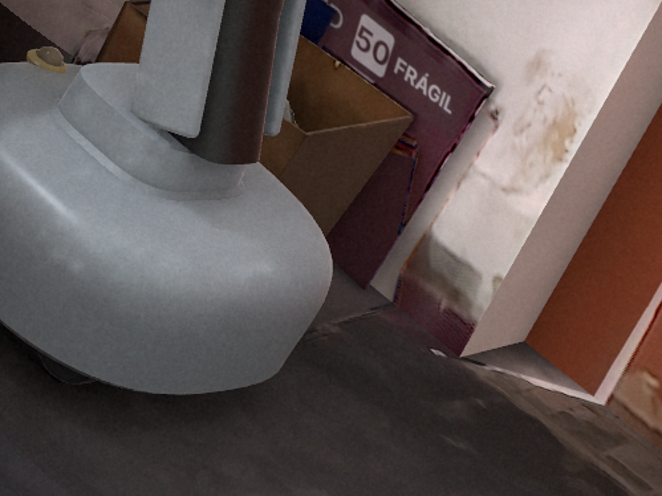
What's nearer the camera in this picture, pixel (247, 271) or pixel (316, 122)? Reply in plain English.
For pixel (247, 271) versus pixel (316, 122), closer to the camera is pixel (247, 271).

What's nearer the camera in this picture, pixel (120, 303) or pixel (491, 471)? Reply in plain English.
For pixel (120, 303) versus pixel (491, 471), closer to the camera is pixel (120, 303).

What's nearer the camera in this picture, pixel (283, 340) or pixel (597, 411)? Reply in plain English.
For pixel (283, 340) versus pixel (597, 411), closer to the camera is pixel (283, 340).

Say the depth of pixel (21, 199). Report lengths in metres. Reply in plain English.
Pixel (21, 199) lies at roughly 3.55 m from the camera.

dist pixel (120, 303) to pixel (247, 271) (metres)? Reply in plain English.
A string stretched from pixel (120, 303) to pixel (247, 271) would measure 0.20 m.

